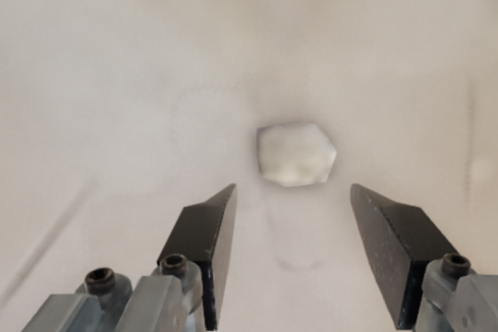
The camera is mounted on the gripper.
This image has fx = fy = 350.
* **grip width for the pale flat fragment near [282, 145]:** 3.7 centimetres
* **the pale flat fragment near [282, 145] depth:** 15.9 centimetres
